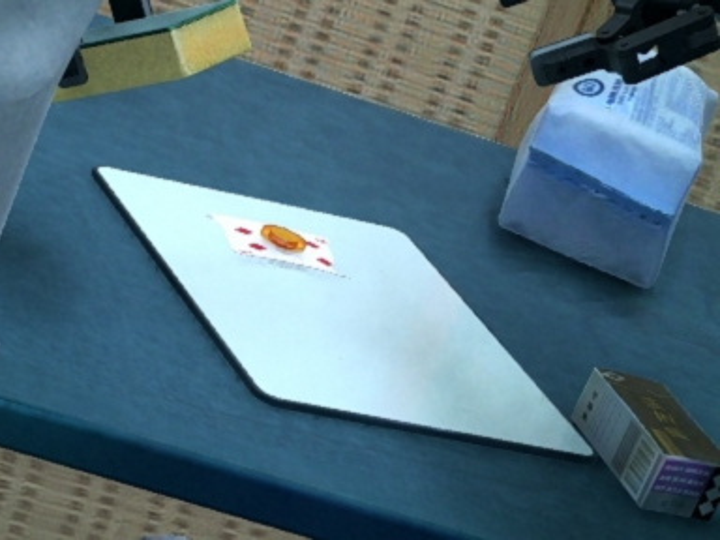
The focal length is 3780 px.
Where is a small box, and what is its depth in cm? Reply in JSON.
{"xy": [651, 435], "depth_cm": 214.0}
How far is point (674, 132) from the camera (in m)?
2.48
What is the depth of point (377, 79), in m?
2.99
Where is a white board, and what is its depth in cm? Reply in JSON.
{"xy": [443, 355], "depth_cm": 222.9}
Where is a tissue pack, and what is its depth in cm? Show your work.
Position in the image: (600, 182)
Endpoints: (530, 125), (689, 187)
Apparent size = √((689 − 530)² + (187 − 125)²) = 171 px
Real size ≈ 11.9 cm
Depth = focal length × real size ÷ apparent size = 3780 × 11.9 ÷ 171 = 263.1 cm
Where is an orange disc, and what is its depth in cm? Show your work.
Position in the image: (282, 242)
Endpoints: (262, 228), (304, 249)
Apparent size = √((304 − 262)² + (249 − 228)²) = 47 px
Real size ≈ 2.9 cm
Depth = focal length × real size ÷ apparent size = 3780 × 2.9 ÷ 47 = 233.2 cm
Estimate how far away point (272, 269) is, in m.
2.26
